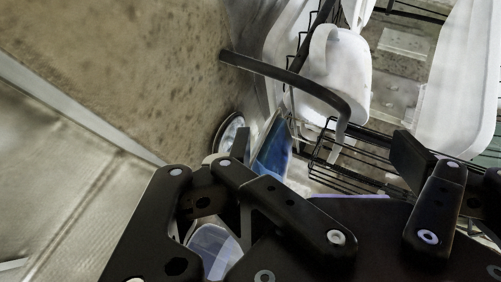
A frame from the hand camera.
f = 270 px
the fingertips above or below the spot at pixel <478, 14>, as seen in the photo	Below.
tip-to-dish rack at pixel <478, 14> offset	249 mm right; 69 mm up; 214 mm forward.
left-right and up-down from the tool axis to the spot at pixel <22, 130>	289 mm left; 42 mm down.
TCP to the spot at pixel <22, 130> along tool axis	108 mm.
